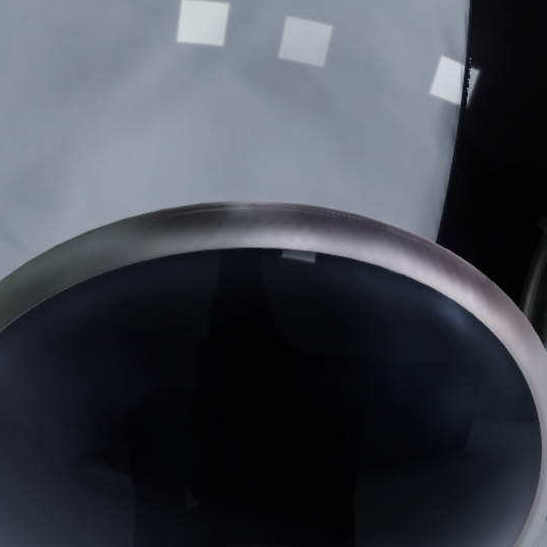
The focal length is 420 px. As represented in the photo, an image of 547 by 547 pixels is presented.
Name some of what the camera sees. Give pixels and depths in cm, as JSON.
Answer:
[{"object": "glass pot lid", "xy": [247, 446], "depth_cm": 6.8}]

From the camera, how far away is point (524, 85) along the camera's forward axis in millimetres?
203

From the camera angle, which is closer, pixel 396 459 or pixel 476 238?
pixel 396 459

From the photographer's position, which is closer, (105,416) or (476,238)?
(105,416)

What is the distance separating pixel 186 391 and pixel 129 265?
0.077 ft

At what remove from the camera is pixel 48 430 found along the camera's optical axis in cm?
6.6

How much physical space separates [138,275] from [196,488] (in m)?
0.040

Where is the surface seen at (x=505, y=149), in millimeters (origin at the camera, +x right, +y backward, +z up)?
(132, -210, 76)

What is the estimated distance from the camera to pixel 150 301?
6.7 cm

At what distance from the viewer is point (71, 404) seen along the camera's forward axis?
6.6 centimetres

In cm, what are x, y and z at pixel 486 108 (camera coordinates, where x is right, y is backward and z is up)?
(11.9, -20.4, 9.7)

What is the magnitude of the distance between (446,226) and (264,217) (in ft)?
0.585

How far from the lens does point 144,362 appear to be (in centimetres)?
6.6

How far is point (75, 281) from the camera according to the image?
0.065 m

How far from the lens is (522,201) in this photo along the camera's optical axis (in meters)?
0.217

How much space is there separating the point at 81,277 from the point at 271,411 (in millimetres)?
40

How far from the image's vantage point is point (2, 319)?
6.4 cm
